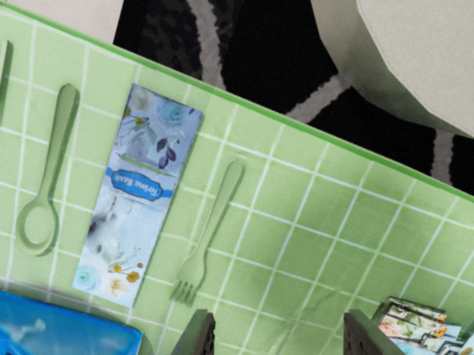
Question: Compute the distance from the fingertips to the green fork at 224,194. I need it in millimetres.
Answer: 186 mm.

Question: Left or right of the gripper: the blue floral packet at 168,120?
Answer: Left.

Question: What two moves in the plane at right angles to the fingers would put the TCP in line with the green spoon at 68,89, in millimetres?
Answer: Left by 156 mm, up by 132 mm.

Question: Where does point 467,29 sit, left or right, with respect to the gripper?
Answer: Right.

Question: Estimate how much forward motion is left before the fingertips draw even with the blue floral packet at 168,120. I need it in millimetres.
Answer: 153 mm.

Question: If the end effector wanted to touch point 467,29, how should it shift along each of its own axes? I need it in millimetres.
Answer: Right by 204 mm, up by 209 mm, forward by 217 mm.

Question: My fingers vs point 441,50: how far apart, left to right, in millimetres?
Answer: Right by 182 mm.

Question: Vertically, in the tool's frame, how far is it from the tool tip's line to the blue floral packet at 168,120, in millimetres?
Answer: Up by 107 mm.

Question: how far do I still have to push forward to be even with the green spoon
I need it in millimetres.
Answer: 154 mm.

